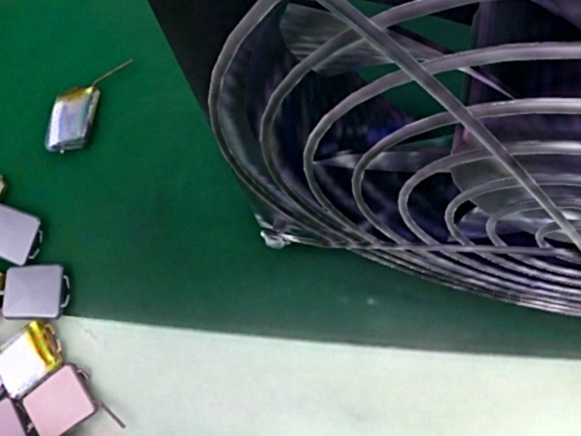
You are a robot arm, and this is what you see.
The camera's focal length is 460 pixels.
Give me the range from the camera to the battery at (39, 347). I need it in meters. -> 0.126
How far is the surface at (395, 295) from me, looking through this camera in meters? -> 0.126
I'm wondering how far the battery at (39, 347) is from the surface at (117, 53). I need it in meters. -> 0.109
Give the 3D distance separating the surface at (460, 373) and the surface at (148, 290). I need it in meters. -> 0.094
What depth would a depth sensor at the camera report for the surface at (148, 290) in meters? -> 0.133
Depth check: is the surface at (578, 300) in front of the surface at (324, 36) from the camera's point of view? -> no
